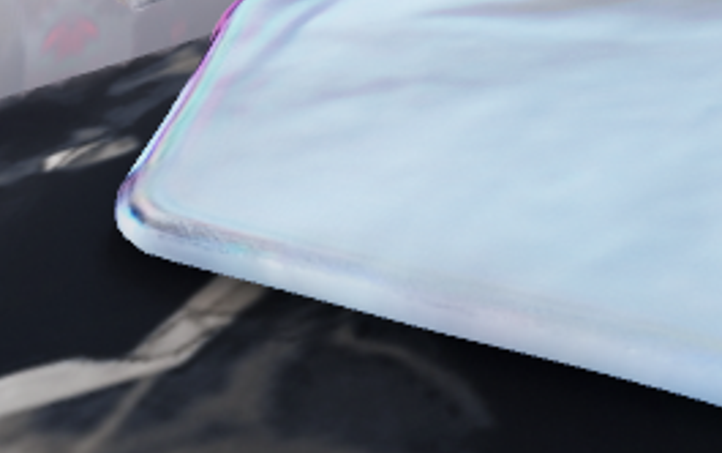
(1) Tell me how far it is between the point at (358,233) and the point at (350,96). (in cm) Return JSON.
Solution: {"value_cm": 7.4}
(2) Tell me how far it is between the point at (657,1) and the point at (445,80). (in cm) Return JSON.
Solution: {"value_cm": 7.9}
(3) Tell me how far it is between the point at (418,268) and the point at (377,437). (in cm) Return JSON.
Solution: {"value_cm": 5.0}
